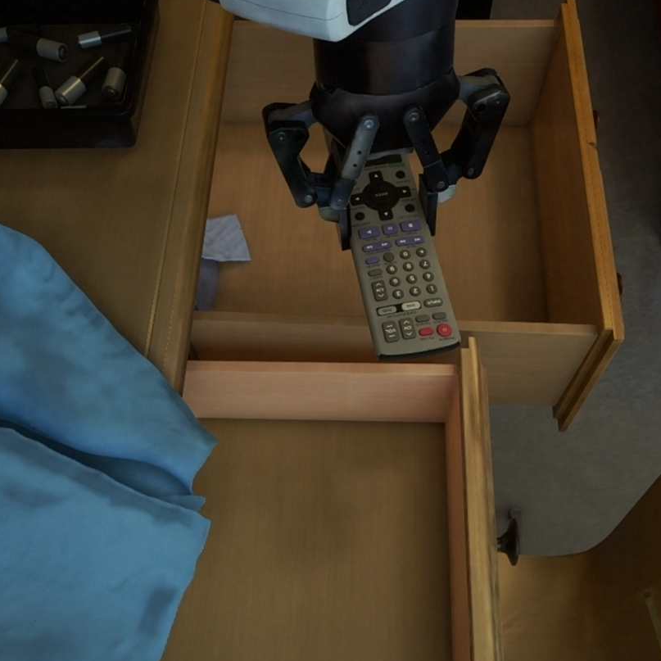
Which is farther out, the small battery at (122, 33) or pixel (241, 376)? The small battery at (122, 33)
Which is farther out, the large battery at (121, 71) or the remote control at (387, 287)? The large battery
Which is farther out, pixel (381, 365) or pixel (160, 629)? Pixel (381, 365)
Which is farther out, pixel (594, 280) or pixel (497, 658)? Pixel (594, 280)
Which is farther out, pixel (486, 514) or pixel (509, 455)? Pixel (509, 455)
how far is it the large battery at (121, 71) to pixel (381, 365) About 309 mm
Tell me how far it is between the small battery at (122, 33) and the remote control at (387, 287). About 336 mm
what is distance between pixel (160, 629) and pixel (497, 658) About 194 mm
